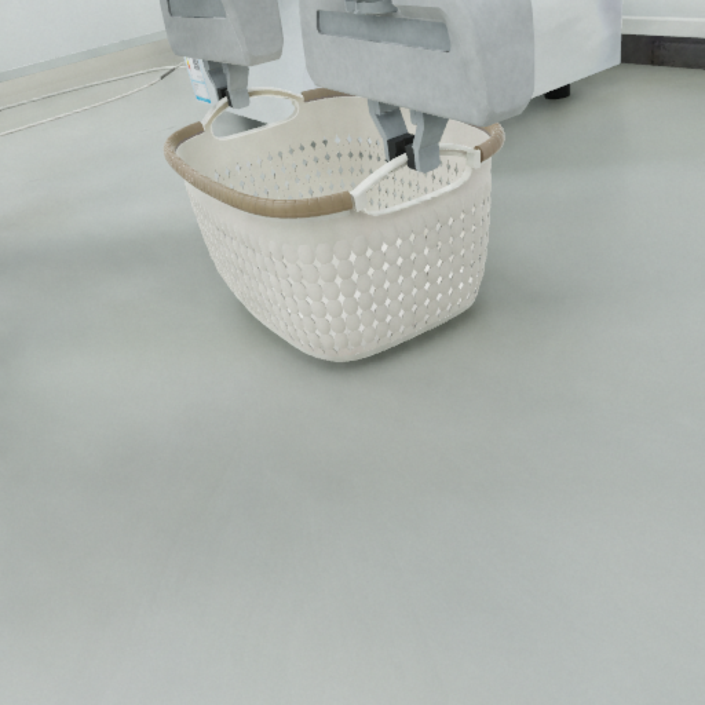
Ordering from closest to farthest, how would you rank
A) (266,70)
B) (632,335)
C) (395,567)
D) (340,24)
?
(395,567) < (340,24) < (632,335) < (266,70)

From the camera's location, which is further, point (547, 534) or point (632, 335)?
point (632, 335)

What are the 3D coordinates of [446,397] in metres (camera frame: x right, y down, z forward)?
(0.071, 0.034, 0.546)

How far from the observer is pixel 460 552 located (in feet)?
1.381

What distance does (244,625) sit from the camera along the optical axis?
403mm

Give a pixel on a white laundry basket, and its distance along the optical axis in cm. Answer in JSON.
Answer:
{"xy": [321, 269], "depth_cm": 53.2}

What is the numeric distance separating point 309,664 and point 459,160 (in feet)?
1.463

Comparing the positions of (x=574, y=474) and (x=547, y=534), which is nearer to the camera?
(x=547, y=534)

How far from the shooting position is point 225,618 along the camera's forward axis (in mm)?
409

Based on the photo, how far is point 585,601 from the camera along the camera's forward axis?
0.381 meters

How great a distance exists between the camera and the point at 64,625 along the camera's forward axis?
424mm

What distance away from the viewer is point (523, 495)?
45.1 cm

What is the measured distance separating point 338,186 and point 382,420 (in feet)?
1.159

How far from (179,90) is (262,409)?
133.3 centimetres

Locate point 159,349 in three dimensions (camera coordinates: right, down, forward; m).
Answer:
(-0.182, -0.003, 0.680)

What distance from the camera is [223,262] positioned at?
2.113 ft

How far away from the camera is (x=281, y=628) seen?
398 mm

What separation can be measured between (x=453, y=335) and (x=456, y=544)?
0.230 meters
